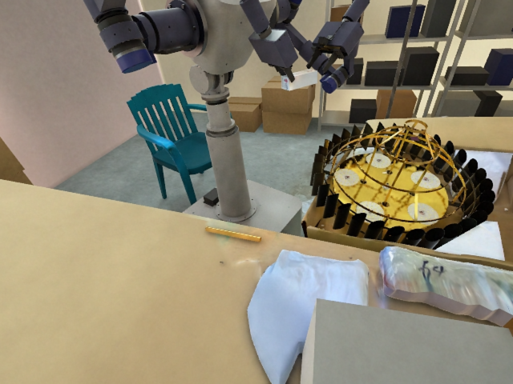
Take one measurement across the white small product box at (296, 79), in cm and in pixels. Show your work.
True size ≈ 12.9 cm
Endpoints: (281, 84), (317, 74)
Size in pixels = √((317 − 281)² + (84 − 74)²) = 37 px
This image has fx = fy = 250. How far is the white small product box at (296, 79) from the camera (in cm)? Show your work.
Distance from the camera = focal length × true size / size in pixels = 250 × 12.9 / 37 = 87.2 cm
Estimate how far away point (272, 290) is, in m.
0.481
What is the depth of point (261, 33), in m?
0.701
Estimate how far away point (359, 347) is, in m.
0.265
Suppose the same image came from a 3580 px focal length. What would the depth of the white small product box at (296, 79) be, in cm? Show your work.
Distance from the camera = focal length × true size / size in pixels = 3580 × 12.9 / 37 = 1248.2 cm
